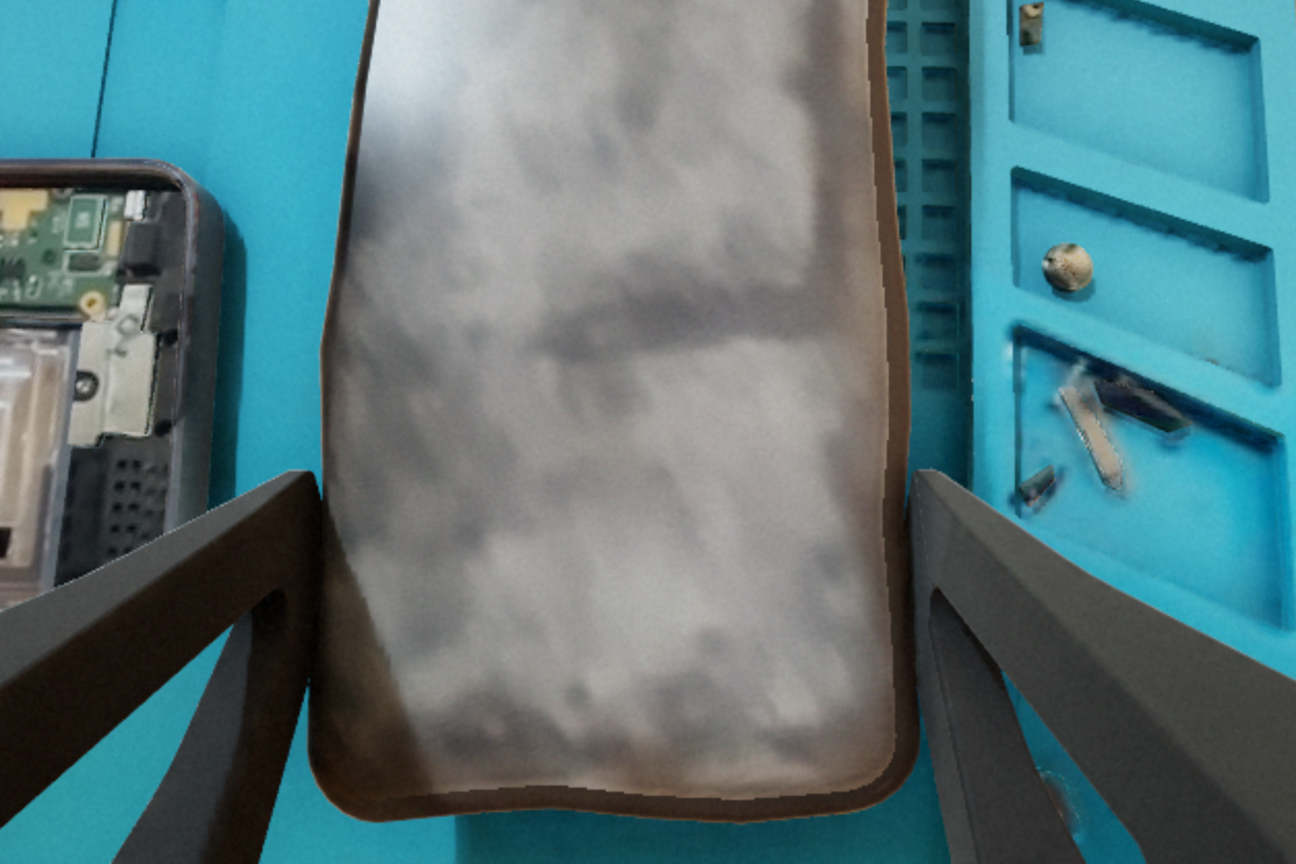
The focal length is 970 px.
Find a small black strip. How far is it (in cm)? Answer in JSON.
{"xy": [1108, 391], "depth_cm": 14.7}
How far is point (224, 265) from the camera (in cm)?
15.9
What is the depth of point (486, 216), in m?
0.118
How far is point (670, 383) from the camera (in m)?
0.115
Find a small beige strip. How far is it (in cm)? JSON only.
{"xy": [1108, 470], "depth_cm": 14.5}
